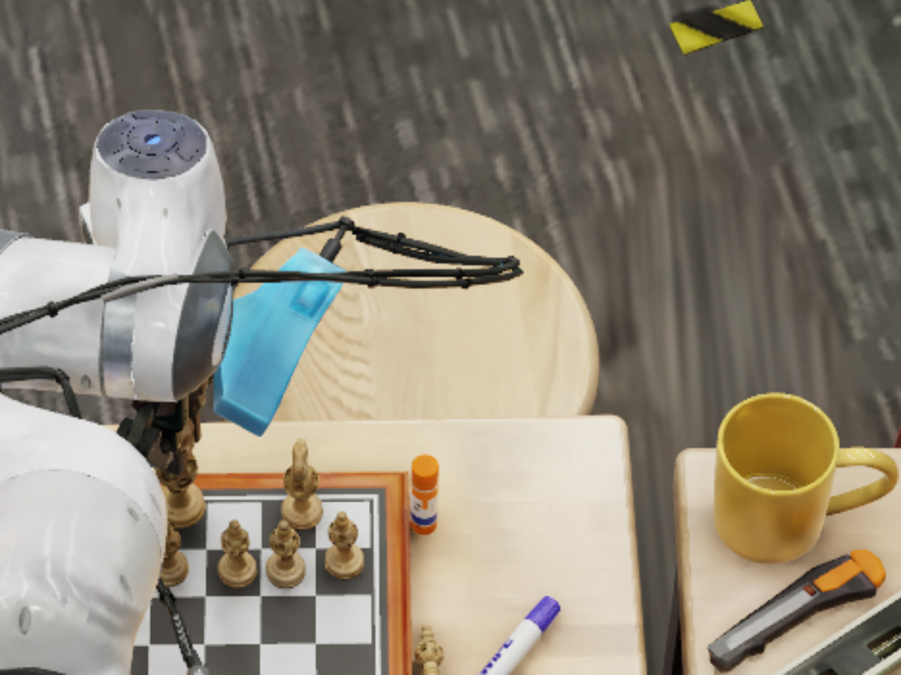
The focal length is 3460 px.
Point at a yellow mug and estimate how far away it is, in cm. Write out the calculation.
Pixel: (780, 479)
Opposite edges: (740, 404), (823, 522)
Apparent span = √((823 - 740)² + (522 - 404)²) = 144 px
Actual span ≈ 10.7 cm
Depth = focal length × actual span / apparent span = 3460 × 10.7 / 144 = 257.1 cm
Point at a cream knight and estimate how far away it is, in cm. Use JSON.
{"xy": [293, 508], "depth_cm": 251.0}
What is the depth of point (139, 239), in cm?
213.9
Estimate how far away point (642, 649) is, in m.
2.48
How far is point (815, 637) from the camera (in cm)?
247.8
